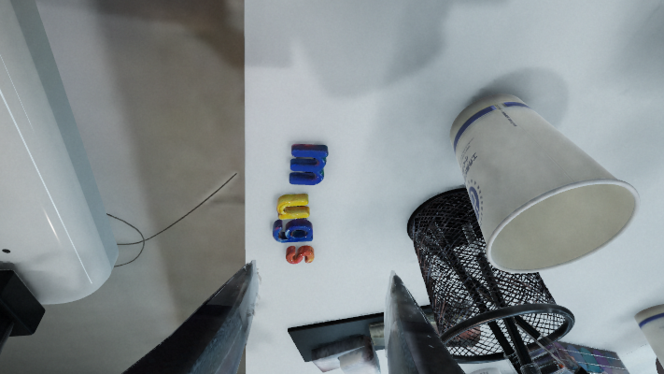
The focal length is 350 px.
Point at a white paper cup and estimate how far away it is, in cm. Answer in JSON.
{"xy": [561, 208], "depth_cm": 20.5}
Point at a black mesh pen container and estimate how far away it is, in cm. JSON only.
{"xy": [447, 200], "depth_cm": 26.7}
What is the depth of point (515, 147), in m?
0.176
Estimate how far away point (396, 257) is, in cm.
33.2
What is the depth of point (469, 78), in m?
0.207
